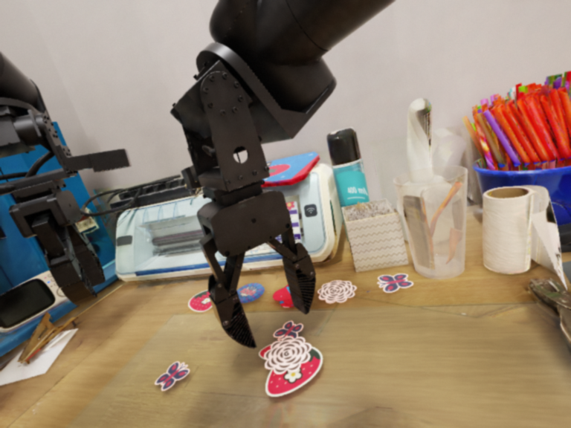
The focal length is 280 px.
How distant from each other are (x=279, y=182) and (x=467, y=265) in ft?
1.024

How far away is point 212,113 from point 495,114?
1.337 ft

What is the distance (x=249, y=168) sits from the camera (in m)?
0.241

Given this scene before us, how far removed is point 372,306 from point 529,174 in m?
0.283

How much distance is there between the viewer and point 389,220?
0.420 meters

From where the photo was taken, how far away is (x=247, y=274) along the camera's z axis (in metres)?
0.549

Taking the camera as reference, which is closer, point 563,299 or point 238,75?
point 238,75

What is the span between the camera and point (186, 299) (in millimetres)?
518

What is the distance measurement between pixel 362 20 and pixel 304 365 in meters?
0.327

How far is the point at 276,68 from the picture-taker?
0.257 m

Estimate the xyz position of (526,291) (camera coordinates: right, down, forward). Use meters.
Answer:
(0.280, 0.090, 0.325)

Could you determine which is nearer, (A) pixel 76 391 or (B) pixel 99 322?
(A) pixel 76 391

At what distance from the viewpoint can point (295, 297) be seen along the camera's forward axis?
1.128ft

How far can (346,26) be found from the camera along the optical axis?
0.224 metres

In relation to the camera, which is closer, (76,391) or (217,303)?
(217,303)

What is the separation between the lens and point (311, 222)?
0.490m

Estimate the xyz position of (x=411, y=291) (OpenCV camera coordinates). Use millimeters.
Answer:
(170, 105, 376)
